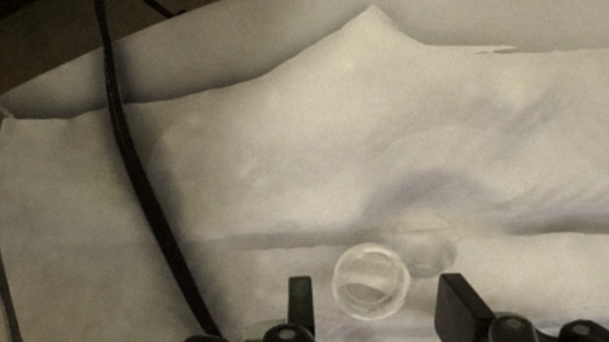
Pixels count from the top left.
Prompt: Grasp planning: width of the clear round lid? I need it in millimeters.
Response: I'd put it at 30 millimeters.

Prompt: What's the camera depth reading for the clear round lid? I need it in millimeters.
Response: 198 millimeters from the camera.

